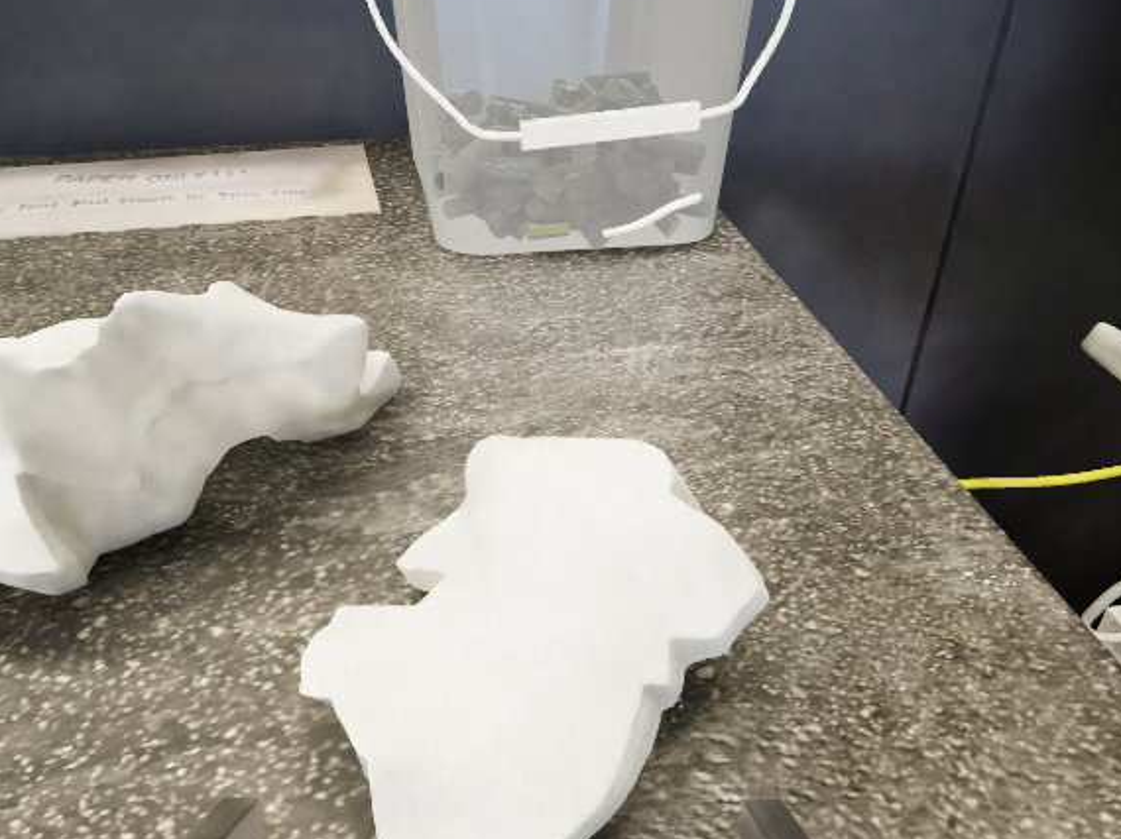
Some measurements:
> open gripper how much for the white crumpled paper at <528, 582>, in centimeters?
about 10.3 cm
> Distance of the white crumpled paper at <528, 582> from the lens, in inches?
about 8.9 in
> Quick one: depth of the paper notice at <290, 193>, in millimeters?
about 599 mm
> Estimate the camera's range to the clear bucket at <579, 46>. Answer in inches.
about 18.0 in
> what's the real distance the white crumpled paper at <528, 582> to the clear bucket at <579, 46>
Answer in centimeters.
about 33.2 cm
